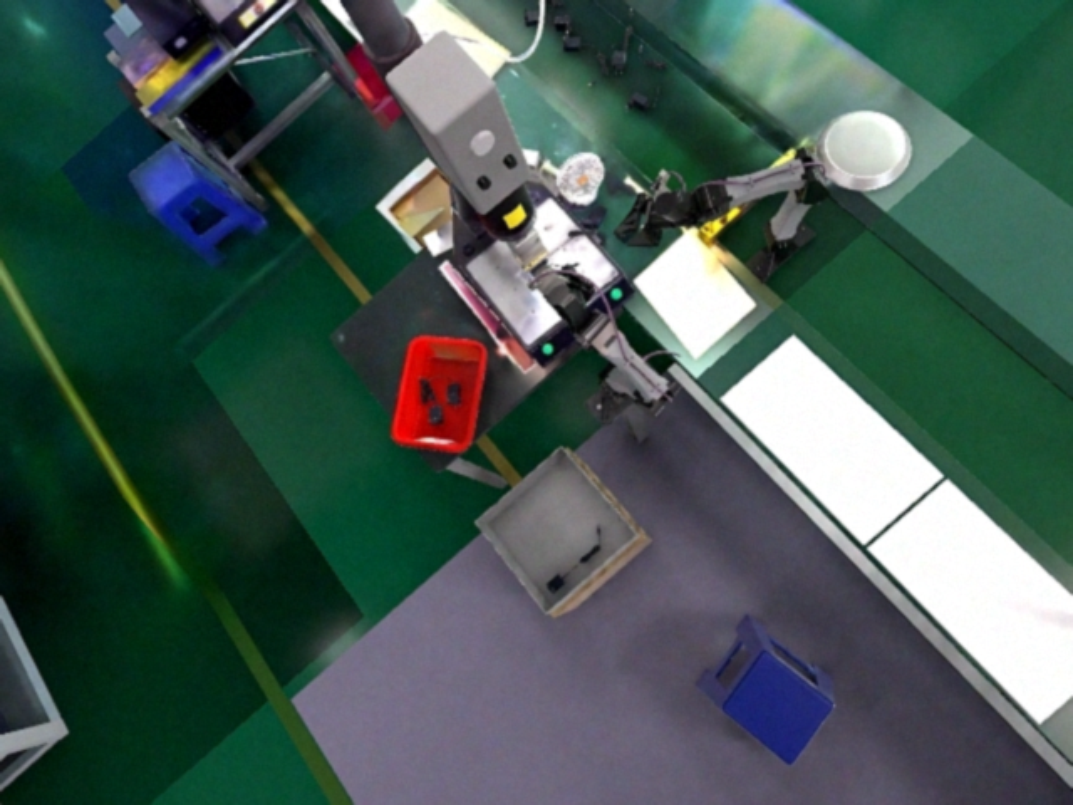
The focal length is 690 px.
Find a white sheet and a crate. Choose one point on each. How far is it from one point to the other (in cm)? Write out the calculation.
White sheet: at (939, 566), depth ≈ 177.0 cm
Crate: at (565, 507), depth ≈ 230.7 cm
Offset in the image plane ≈ 94.3 cm
Depth offset = 230.7 − 177.0 = 53.7 cm
Straight-line distance = √(offset in the image plane² + depth offset²) = √(94.3² + 53.7²) = 108.5 cm
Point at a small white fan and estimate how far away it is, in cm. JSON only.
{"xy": [574, 190], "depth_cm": 209.5}
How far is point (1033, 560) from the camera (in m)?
1.729
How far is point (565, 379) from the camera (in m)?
2.878
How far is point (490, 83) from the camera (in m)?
1.241
